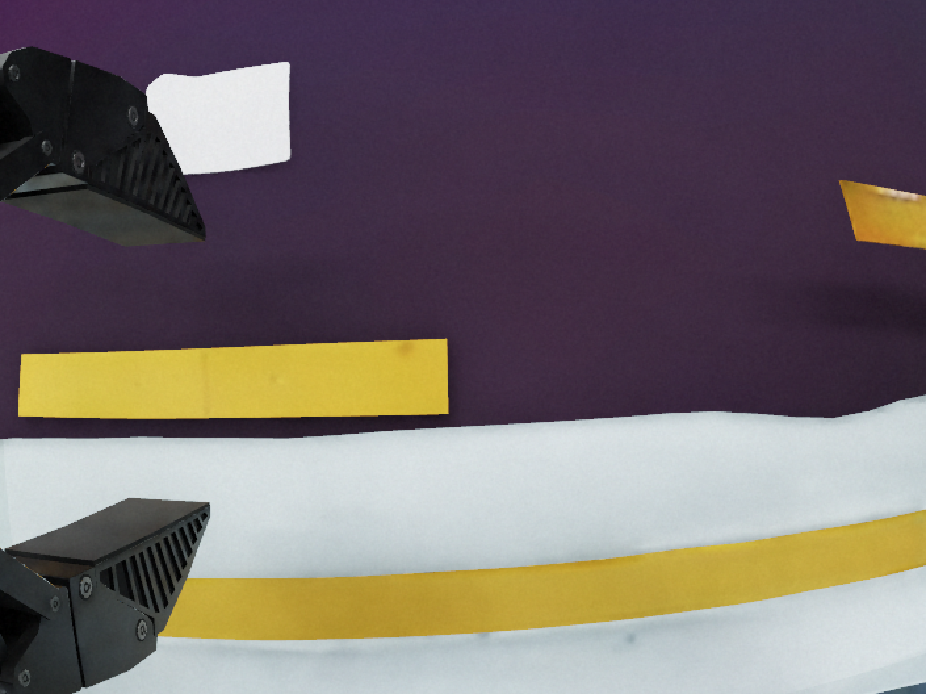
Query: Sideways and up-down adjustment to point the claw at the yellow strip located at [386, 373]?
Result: right 6.1 centimetres; down 0.1 centimetres
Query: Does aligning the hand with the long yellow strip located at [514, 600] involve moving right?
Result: yes
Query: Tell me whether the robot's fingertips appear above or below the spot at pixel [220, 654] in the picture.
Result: above
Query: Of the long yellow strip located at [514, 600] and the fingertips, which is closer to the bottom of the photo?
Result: the long yellow strip located at [514, 600]
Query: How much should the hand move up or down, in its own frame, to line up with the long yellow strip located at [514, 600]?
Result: down 8.0 centimetres
